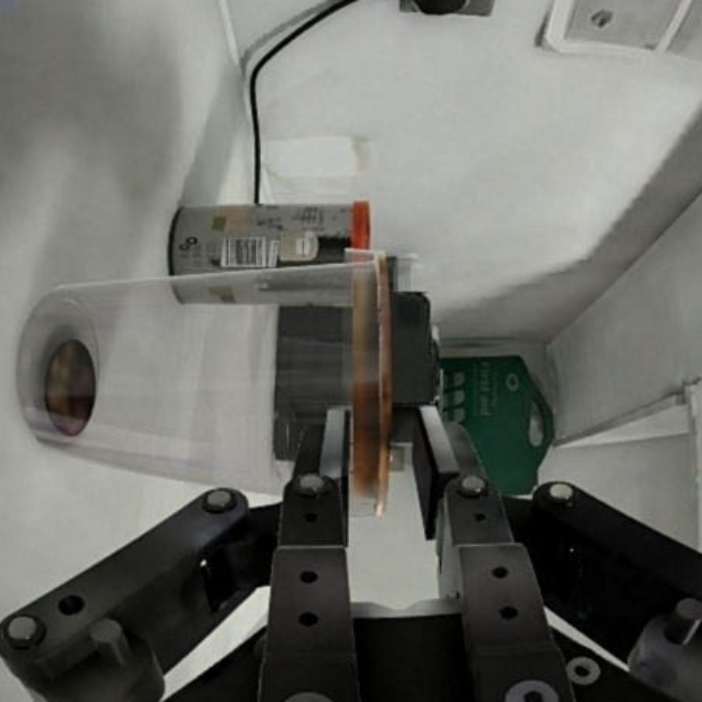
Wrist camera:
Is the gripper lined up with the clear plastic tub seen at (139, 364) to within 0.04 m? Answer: No
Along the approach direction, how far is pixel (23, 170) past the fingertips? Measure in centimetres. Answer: 3.5 cm
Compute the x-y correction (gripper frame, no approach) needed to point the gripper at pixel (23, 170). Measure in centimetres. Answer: 13.5 cm to the left, 8.3 cm up
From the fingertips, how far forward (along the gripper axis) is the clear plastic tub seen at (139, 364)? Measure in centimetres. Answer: 1.2 cm
